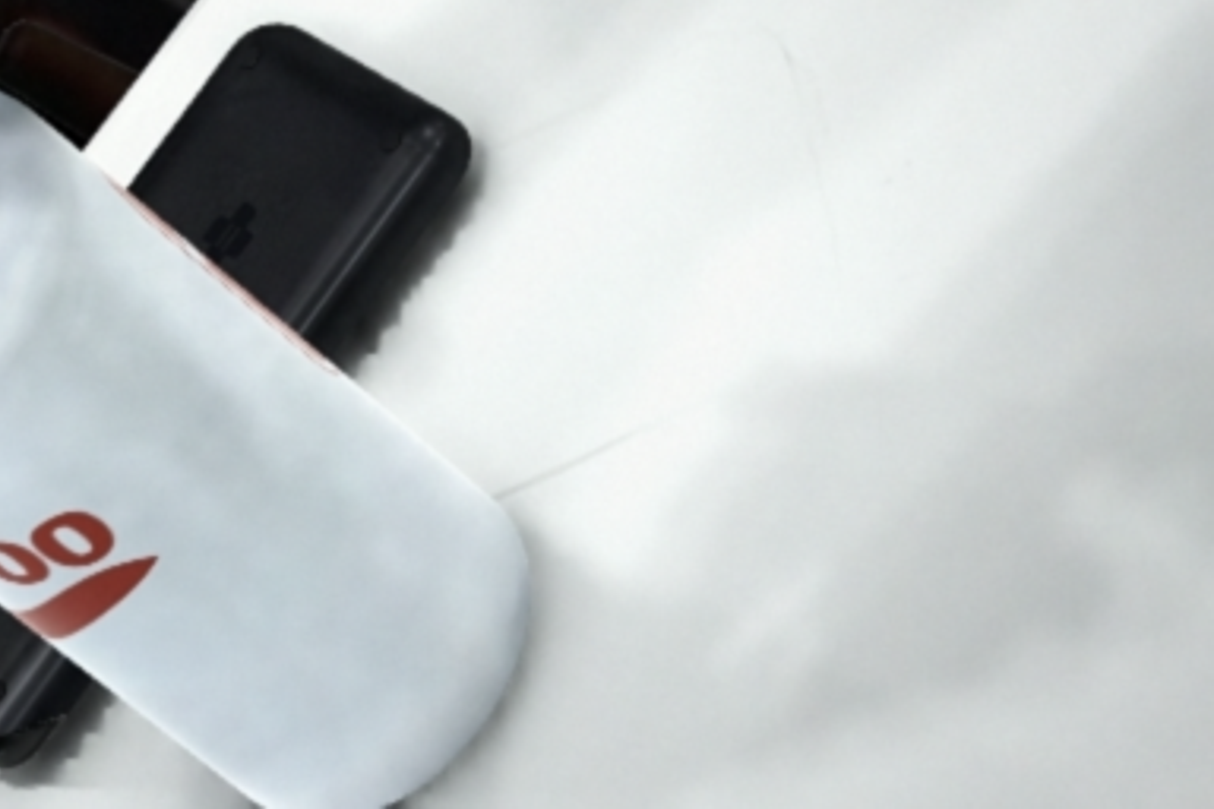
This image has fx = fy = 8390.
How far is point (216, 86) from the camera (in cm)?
207.3
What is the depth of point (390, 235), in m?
2.020
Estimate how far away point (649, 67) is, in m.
2.018
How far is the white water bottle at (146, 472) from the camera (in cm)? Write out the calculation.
Actual size ≈ 8.9 cm
Edges: (27, 625), (271, 314)
Apparent size = sqrt((271 - 27)^2 + (625 - 314)^2) = 395 px
Depth = focal length * actual size / apparent size = 8390 * 8.9 / 395 = 189.0 cm
